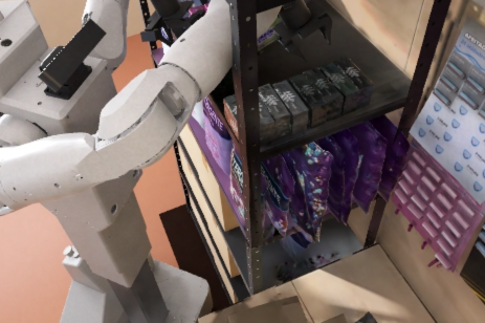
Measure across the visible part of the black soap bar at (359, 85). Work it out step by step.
Physical size: about 11.6 cm
Endpoints: (345, 56), (368, 104)
Apparent size = sqrt((368 - 345)^2 + (104 - 56)^2) = 53 px
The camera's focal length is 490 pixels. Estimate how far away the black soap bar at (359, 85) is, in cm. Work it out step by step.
Depth = focal length * physical size / apparent size = 490 * 11.6 / 53 = 107.2 cm
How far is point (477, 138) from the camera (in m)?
0.913
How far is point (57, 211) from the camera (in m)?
1.363
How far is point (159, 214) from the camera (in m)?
2.747
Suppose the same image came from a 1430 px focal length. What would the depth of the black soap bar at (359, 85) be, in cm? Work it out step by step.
Depth = focal length * physical size / apparent size = 1430 * 11.6 / 53 = 313.0 cm
